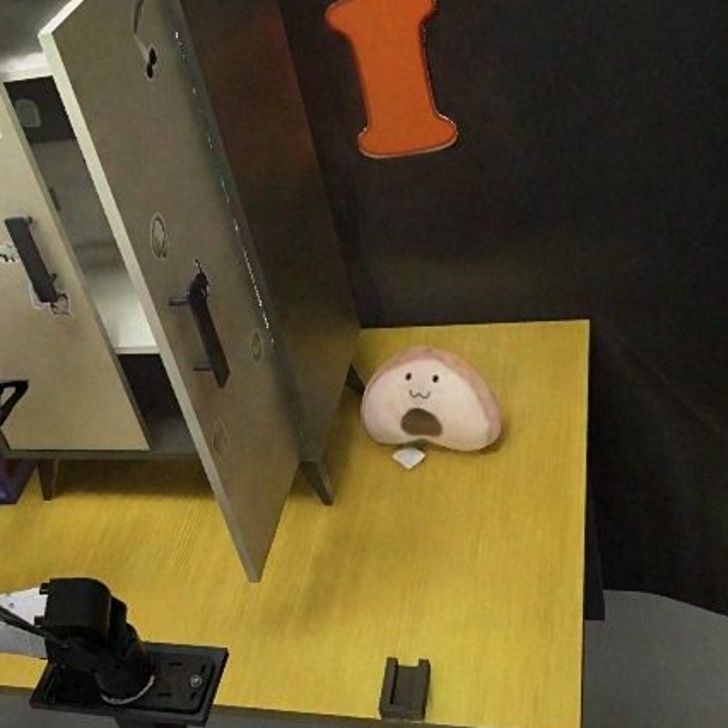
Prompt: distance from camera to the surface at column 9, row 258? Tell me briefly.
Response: Somewhere near 146 centimeters.

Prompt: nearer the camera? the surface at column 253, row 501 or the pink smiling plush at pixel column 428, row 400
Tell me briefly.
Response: It's the surface at column 253, row 501.

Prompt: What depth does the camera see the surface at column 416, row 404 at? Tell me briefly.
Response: About 168 centimeters from the camera.

